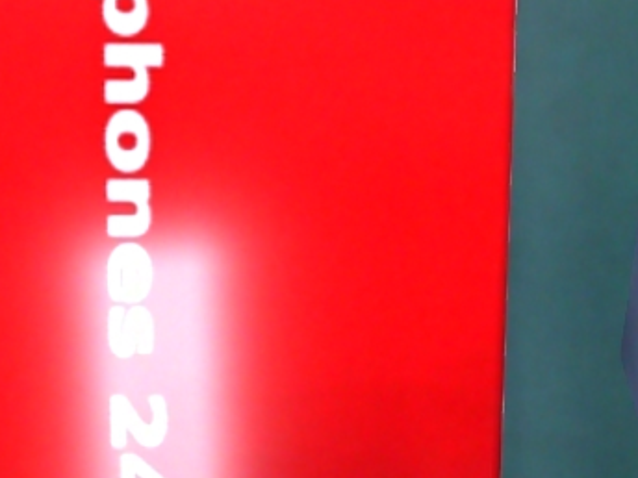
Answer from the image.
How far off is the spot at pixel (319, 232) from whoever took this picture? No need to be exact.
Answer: roughly 6 inches
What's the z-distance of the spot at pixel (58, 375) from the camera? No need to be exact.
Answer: roughly 6 inches
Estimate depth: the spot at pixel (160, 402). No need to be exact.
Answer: roughly 6 inches
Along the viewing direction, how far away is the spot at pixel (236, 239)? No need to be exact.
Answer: roughly 6 inches
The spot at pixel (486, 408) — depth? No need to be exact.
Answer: roughly 6 inches
